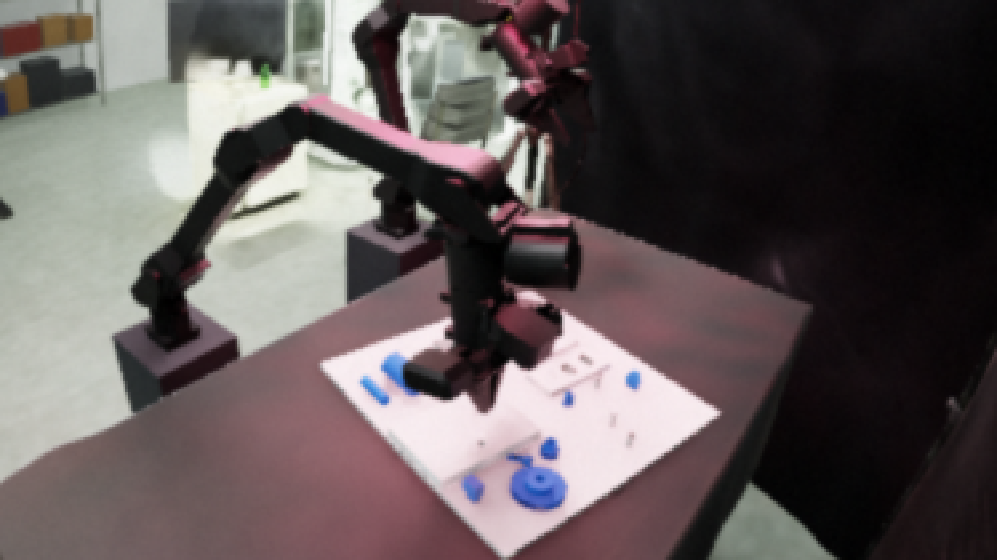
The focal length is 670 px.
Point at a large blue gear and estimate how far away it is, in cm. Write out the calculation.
Location: (523, 489)
Opposite edges: (509, 489), (567, 489)
Size in the image = 567 - 509 = 58 px
Real size: about 6.3 cm
Depth = focal length * real size / size in the image = 670 * 6.3 / 58 = 72.8 cm
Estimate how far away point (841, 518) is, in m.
1.503
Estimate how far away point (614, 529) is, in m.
0.675
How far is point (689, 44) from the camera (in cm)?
180.1
